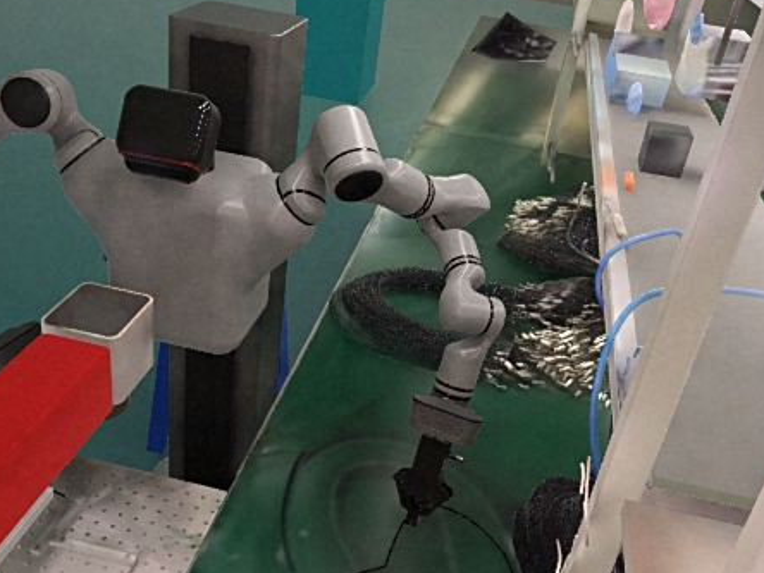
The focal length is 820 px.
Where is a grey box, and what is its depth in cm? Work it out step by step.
Pixel: (670, 145)
Edge pixels: (657, 175), (672, 124)
Span in the image = sqrt((672 - 657)**2 + (175 - 124)**2) = 53 px
True span ~ 9.2 cm
Distance = focal length * true span / span in the image = 820 * 9.2 / 53 = 142.3 cm
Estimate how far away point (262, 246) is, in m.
1.120
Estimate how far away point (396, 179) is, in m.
1.118
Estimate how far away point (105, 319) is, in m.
1.005
